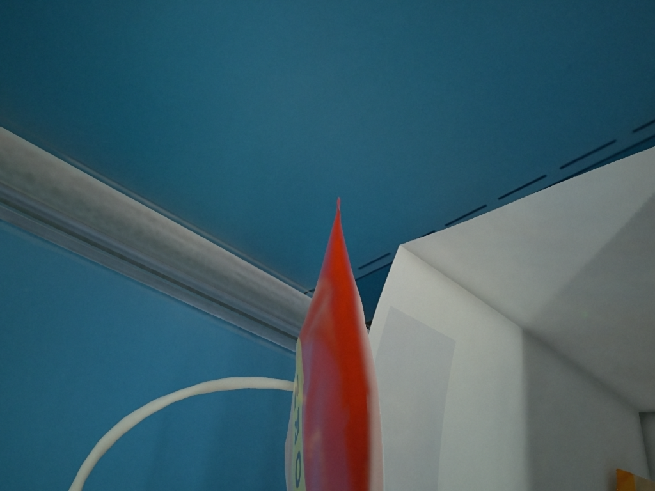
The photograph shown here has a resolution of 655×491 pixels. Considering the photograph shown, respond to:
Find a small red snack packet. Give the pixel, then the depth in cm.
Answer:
[313,447], 7.7 cm

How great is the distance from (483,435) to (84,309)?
28.5cm

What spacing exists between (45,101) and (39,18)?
0.06m

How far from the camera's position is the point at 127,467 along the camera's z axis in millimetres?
341

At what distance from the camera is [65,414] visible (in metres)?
0.33

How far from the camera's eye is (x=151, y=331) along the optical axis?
39.6 cm

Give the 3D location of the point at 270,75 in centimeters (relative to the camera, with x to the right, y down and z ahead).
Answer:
(-3.2, -9.6, 28.3)

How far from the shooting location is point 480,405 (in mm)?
237

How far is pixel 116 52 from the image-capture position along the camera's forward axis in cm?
27.7

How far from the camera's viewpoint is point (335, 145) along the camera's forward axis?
32.2 centimetres

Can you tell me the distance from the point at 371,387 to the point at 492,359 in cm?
19.0

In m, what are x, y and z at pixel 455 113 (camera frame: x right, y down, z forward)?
(0.076, -0.078, 0.295)

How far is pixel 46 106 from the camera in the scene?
31.3 cm

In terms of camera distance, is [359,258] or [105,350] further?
[359,258]

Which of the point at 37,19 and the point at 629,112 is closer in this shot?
the point at 37,19

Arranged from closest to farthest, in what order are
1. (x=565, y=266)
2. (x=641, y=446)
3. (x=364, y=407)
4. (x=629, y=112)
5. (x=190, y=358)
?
(x=364, y=407) < (x=565, y=266) < (x=629, y=112) < (x=641, y=446) < (x=190, y=358)

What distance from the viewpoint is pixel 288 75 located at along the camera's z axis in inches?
11.09

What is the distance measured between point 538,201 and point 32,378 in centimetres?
31.8
